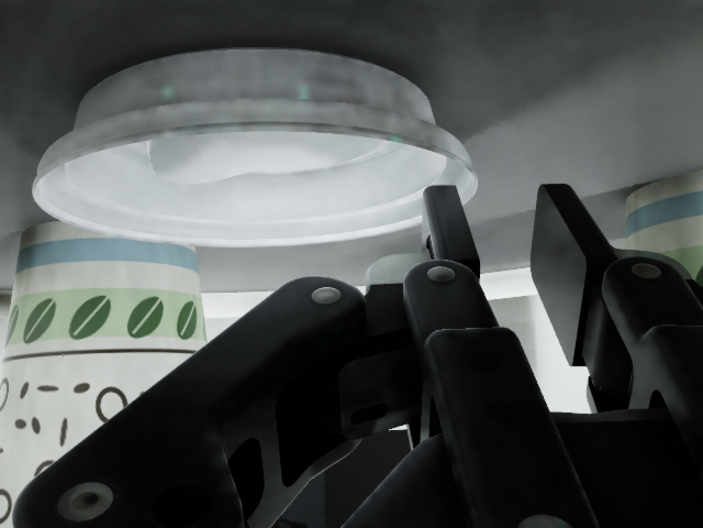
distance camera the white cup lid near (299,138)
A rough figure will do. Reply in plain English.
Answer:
It's 18 centimetres away.
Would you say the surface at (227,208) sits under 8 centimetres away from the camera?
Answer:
No.
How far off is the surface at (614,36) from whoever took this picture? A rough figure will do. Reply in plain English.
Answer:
Roughly 14 centimetres from the viewpoint.
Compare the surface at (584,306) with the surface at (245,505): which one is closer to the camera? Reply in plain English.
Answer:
Should be the surface at (245,505).
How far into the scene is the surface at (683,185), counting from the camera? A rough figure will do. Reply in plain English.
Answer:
23 centimetres or so.
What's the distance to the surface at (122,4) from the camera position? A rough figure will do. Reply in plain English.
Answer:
The camera is 12 centimetres from the surface at (122,4).
